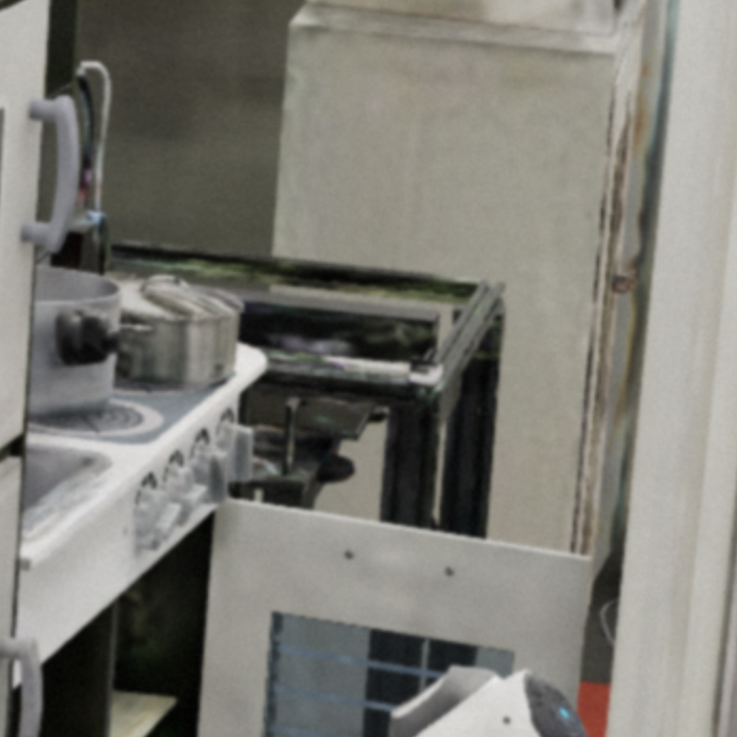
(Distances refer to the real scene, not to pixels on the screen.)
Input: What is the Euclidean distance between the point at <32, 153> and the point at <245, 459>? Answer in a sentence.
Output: The point at <32, 153> and the point at <245, 459> sit about 0.7m from each other.
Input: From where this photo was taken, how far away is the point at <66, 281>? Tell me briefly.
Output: The point at <66, 281> is at a depth of 3.7m.
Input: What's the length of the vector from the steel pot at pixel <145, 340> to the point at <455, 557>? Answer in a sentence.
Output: A straight line from the steel pot at pixel <145, 340> to the point at <455, 557> would be 0.3m long.
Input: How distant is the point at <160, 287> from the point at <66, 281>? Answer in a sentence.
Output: The 3D distance between the point at <66, 281> and the point at <160, 287> comes to 0.1m.
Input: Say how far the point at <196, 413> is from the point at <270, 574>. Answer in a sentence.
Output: The vector from the point at <196, 413> to the point at <270, 574> has a length of 0.2m.
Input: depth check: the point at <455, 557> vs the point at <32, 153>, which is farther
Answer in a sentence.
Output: Comparing the point at <32, 153> and the point at <455, 557>, the more distant object is the point at <455, 557>.
